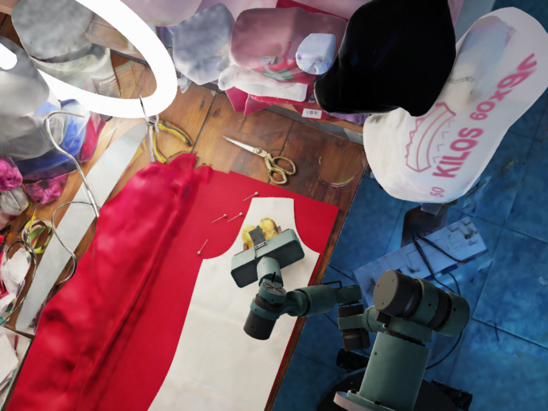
- Compute the norm of the vector from the large red fabric seen at <116, 351> to the long silver metal strip seen at <109, 174>. [centimeters] Tell me briefly.
- About 42 centimetres.
- From where the camera is, is the big white bag seen at <497, 43> the more distant one compared to the large red fabric seen at <116, 351>? True or false?
- False
- How far back from the lens is the spot at <182, 273>? [centimeters] Tell me briefly.
- Approximately 153 centimetres.
- How far does the spot at <383, 266> lie from the point of view of this shot? [centimeters] Tell me briefly.
- Depth: 203 centimetres.
- Is the distance from the camera to the long silver metal strip seen at <109, 174> smaller than the distance from the camera to the spot at <431, 16>? True or false?
- False
- Please determine how far apart the big white bag seen at <497, 43> and the spot at <417, 31> are. [centimeters] Tell me briefly.
- The distance is about 17 centimetres.
